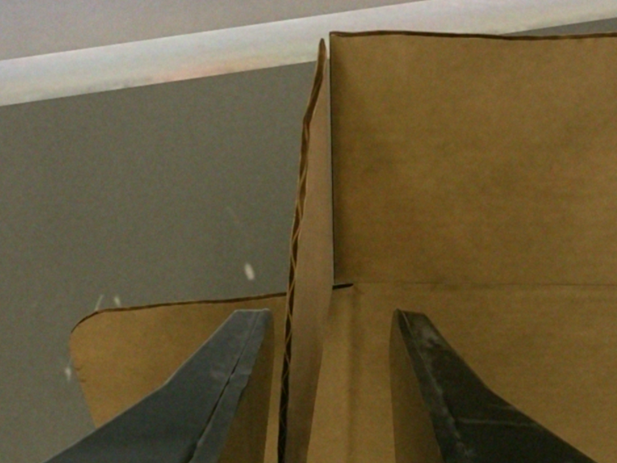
[request] What's the difference between how far the spot at pixel (85, 282) is and how far the spot at pixel (521, 91) is from the camera, in inches?
[reply] 12 inches.
[request] How far is the spot at pixel (521, 91) from the spot at pixel (39, 409), in inches?
[reply] 13 inches.
[request] In terms of distance to the camera, which is greater: the spot at pixel (540, 346) or the spot at pixel (433, 213)?
[reply] The spot at pixel (540, 346).
[request] Distance of the spot at pixel (433, 213) relative to the spot at pixel (540, 346), in inches?
[reply] 2 inches.
[request] The spot at pixel (519, 84) from the spot at pixel (85, 282), distance, in inches?
[reply] 13 inches.
[request] Of the spot at pixel (453, 163) and the spot at pixel (39, 409), which lies nearer to the camera?
[reply] The spot at pixel (453, 163).
[request] distance camera the spot at pixel (519, 84)
Use inches.
[reply] 5 inches.
